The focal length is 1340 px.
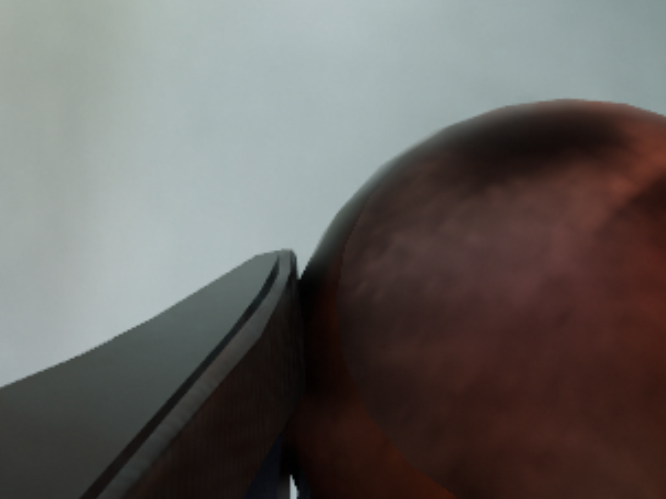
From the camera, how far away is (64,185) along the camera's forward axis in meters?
0.227

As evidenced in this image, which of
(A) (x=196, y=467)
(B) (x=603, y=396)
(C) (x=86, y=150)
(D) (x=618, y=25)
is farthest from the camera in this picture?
(C) (x=86, y=150)

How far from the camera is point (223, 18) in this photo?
22.2 centimetres

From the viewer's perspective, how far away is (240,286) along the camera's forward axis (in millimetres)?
96

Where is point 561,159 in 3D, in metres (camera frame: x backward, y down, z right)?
(-0.096, -0.007, 0.017)

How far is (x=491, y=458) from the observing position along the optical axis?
89 millimetres

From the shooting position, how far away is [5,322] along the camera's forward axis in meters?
0.226

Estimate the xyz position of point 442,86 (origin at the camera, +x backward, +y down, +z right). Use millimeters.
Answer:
(-221, -27, 18)

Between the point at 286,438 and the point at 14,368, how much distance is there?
5.13 inches

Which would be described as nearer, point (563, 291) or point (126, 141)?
point (563, 291)

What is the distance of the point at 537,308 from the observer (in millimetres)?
89

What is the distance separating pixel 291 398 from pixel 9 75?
0.141 metres

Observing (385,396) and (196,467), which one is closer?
(196,467)

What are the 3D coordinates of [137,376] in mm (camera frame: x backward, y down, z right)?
(-72, 7, -10)

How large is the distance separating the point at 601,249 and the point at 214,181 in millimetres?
143

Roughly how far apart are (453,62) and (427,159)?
0.397ft

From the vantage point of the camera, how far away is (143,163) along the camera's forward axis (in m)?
0.227

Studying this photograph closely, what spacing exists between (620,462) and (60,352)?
15.5 cm

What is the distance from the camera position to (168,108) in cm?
22.6

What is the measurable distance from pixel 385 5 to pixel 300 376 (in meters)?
0.132

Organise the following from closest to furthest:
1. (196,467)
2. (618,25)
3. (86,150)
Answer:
(196,467) < (618,25) < (86,150)

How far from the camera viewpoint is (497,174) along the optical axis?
96 millimetres

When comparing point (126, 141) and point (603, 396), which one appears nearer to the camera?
point (603, 396)
